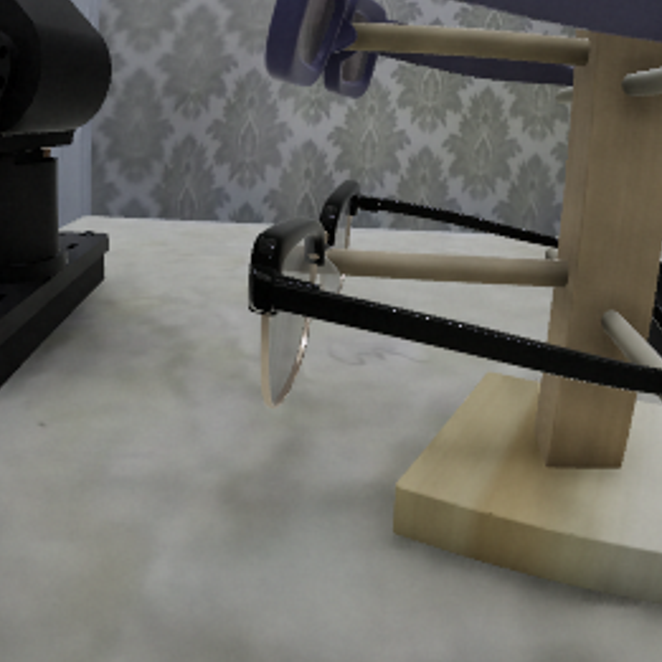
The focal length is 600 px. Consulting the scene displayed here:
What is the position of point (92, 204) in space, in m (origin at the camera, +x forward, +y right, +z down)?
(0.693, -0.300, -0.145)

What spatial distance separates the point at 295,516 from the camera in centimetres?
17.7

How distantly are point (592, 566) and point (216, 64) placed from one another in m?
0.654

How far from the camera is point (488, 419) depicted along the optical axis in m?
0.197

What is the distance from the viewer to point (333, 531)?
17.0 centimetres

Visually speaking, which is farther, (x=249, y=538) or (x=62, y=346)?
(x=62, y=346)

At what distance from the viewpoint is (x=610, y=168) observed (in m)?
0.137

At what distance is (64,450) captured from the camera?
19.9cm

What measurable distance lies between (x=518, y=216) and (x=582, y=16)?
663mm

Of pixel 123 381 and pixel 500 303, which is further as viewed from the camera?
pixel 500 303

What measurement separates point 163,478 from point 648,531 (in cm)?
14.6

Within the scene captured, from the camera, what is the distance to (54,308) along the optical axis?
30.3 centimetres

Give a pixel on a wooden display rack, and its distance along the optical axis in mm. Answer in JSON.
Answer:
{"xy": [579, 460], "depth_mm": 165}

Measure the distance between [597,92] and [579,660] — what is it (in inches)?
5.55

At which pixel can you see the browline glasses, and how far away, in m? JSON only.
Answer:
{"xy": [280, 290], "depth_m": 0.101}

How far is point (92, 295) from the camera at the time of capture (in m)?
0.364

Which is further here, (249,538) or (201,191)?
(201,191)

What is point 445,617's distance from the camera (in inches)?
5.38

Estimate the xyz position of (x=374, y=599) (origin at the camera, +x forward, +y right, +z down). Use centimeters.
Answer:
(14.4, 0.9, 6.9)
